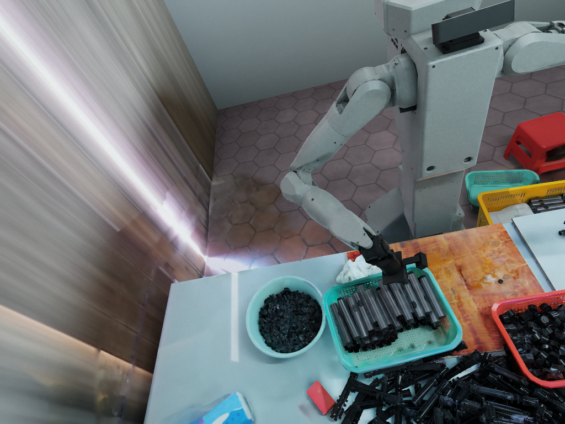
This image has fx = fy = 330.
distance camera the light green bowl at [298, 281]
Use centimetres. 129.0
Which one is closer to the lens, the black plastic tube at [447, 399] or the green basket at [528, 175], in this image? black plastic tube
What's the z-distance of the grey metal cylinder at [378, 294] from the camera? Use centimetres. 115.1
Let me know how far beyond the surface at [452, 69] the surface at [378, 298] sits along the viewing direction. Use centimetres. 28.7
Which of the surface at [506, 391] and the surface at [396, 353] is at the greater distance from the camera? surface at [396, 353]
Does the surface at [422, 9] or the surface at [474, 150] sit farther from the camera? surface at [474, 150]
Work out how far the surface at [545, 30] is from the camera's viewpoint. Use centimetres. 96.8
